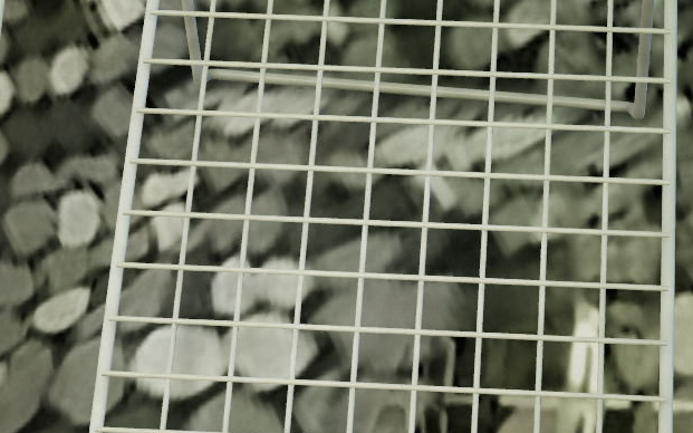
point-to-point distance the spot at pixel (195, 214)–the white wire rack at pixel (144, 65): 0.09 metres.
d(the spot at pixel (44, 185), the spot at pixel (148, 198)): 0.06 metres.
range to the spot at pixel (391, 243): 1.40 metres.
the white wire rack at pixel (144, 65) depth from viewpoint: 1.28 metres.
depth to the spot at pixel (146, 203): 1.43 metres.
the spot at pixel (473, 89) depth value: 1.45 metres.
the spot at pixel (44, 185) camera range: 1.44 metres.
